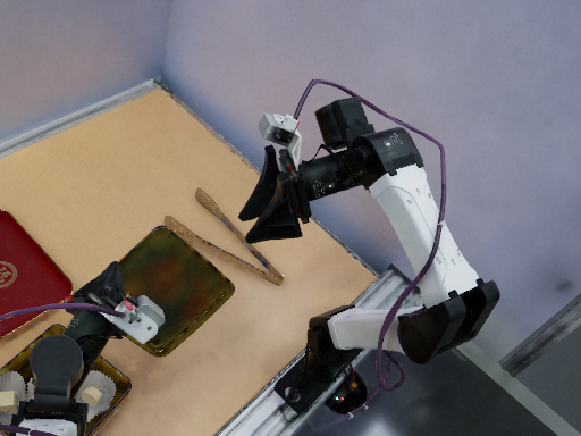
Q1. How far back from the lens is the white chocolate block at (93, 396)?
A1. 0.975 m

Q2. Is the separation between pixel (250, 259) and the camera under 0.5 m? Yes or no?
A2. No

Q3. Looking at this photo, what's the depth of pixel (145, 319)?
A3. 0.772 m

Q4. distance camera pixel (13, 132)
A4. 1.295 m

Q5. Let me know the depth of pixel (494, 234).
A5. 1.135 m

